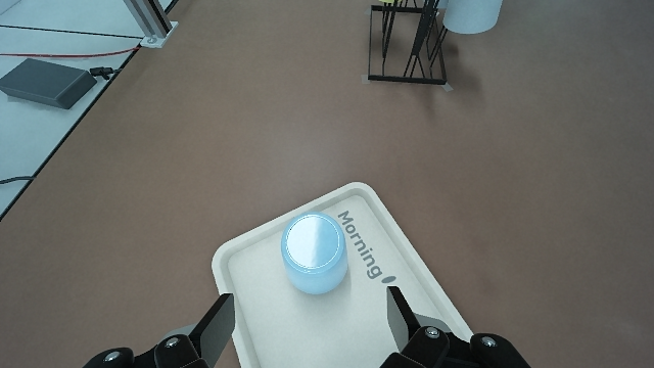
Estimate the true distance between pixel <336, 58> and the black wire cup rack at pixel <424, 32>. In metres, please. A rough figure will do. 0.17 m
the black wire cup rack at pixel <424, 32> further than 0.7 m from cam no
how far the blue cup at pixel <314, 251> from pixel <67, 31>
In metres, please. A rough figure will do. 0.74 m
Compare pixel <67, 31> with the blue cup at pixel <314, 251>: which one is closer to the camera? the blue cup at pixel <314, 251>
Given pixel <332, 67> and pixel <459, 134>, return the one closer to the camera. pixel <459, 134>
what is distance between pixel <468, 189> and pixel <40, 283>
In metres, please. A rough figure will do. 0.53 m
